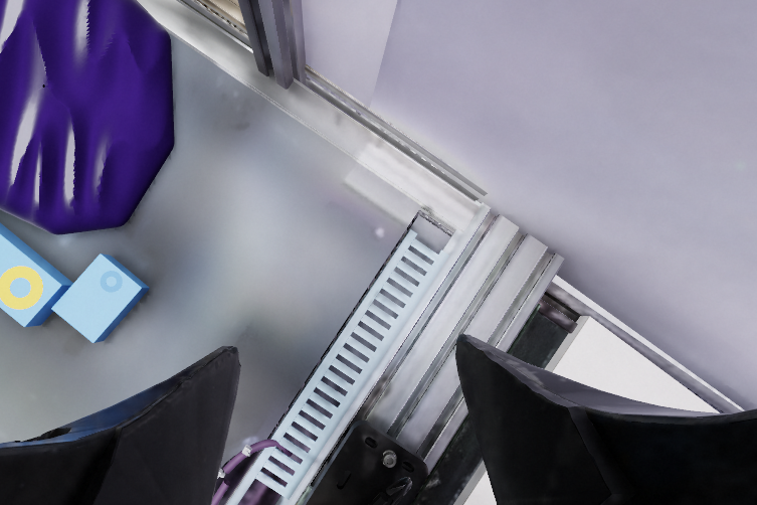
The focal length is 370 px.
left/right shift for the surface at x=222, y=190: left: 0.095 meters
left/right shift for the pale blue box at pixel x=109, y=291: left: 0.178 meters
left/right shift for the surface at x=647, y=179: right: 0.168 meters
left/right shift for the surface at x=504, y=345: right: 0.140 meters
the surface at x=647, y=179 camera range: 0.203 meters
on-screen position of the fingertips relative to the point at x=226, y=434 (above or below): above
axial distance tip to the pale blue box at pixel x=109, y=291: 0.114 meters
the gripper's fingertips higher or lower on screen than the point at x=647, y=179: lower
